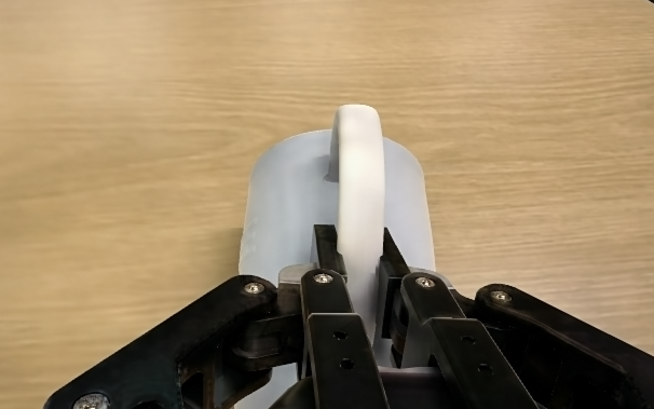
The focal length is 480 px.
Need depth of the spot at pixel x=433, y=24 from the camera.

38.8 centimetres

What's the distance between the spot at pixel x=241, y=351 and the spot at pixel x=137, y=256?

16.6 centimetres

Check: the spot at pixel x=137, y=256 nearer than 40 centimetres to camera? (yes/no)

yes

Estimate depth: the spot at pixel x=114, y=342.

23.8 centimetres

